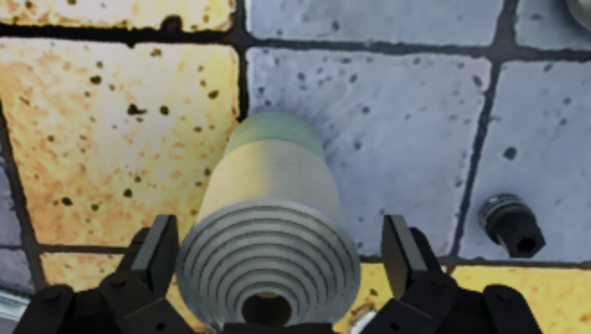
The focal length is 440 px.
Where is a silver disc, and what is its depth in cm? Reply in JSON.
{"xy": [213, 280], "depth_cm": 16.8}
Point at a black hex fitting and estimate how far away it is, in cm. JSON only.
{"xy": [507, 217], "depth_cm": 28.7}
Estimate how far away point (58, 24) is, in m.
0.258
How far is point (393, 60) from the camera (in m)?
0.266
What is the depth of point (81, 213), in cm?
31.2
